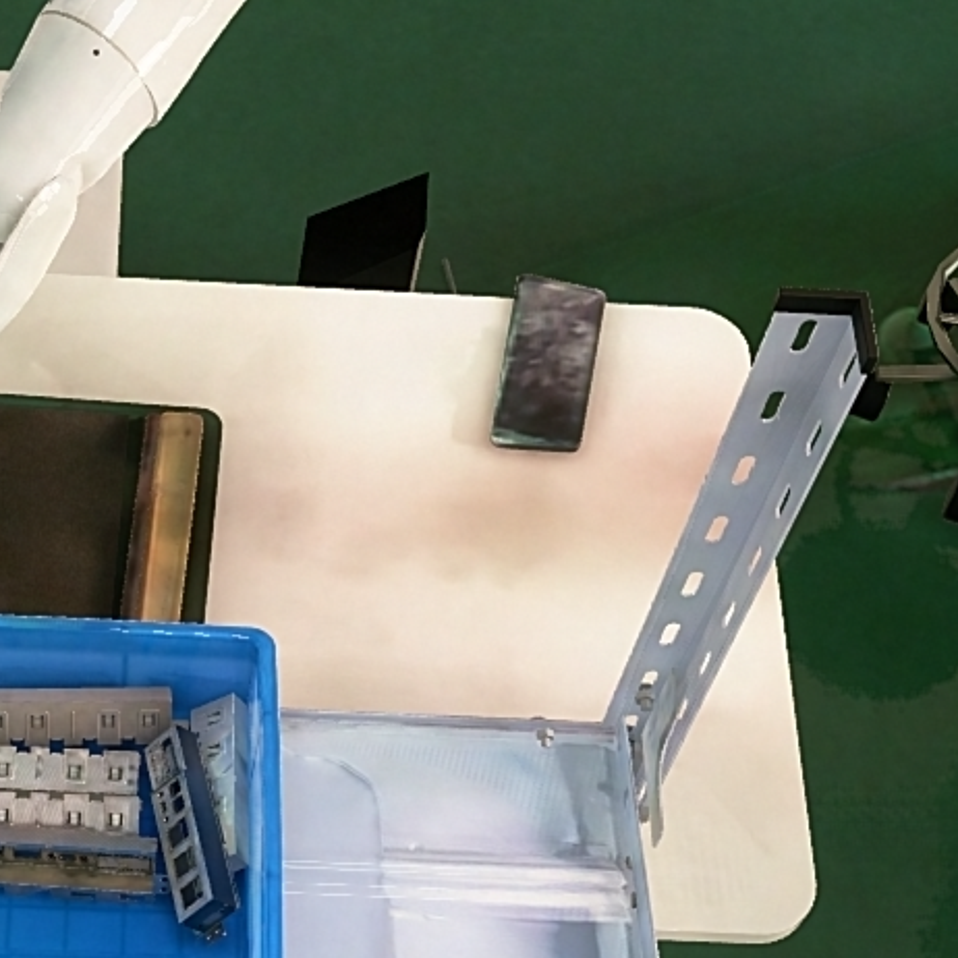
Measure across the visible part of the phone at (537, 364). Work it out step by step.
True size ≈ 7.5 cm
Edges: (504, 359), (593, 374)
Size in the image = √((593 - 504)² + (374 - 359)²) = 90 px
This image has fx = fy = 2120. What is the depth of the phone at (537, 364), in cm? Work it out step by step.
Depth = focal length · true size / size in the image = 2120 · 7.5 / 90 = 176.7 cm
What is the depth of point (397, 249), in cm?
232.0
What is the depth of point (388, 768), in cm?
124.4
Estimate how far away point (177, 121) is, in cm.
277.3
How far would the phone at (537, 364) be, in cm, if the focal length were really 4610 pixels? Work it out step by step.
Depth = focal length · true size / size in the image = 4610 · 7.5 / 90 = 384.2 cm
